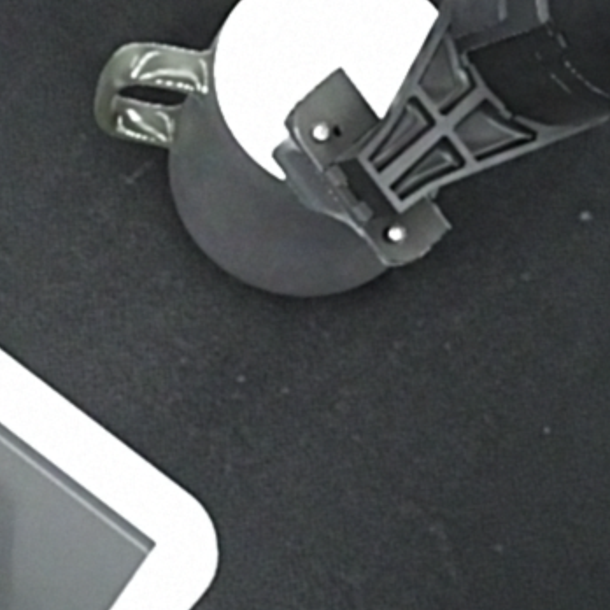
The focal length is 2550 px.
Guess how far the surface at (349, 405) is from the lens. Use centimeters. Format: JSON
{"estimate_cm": 88.4}
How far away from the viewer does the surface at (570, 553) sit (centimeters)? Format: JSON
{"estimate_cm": 88.0}
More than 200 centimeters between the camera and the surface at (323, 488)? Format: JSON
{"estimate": false}
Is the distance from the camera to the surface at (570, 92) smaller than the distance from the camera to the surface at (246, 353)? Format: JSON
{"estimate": true}
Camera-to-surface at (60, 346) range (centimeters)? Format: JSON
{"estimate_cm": 87.3}
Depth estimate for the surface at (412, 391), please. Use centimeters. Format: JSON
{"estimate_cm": 89.0}
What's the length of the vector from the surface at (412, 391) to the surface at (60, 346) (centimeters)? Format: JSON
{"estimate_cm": 12.3}
